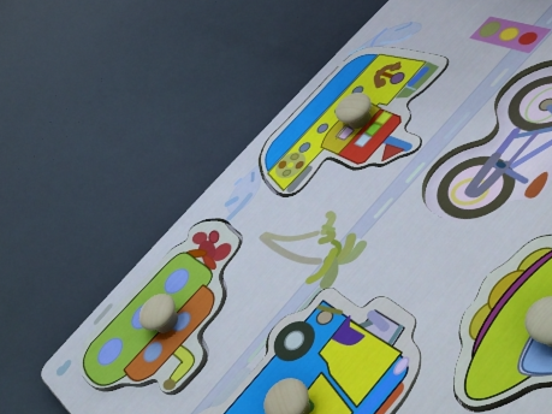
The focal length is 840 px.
Between the point at (203, 64) and the point at (126, 267), which is at greater depth? Reply in plain English. -> The point at (203, 64) is further away.
Between the point at (27, 0) and the point at (49, 228), which is at greater depth? Reply in plain English. -> The point at (27, 0) is further away.
What's the camera's distance to the point at (197, 366)? Reply in plain English. -> 0.271 m or so.
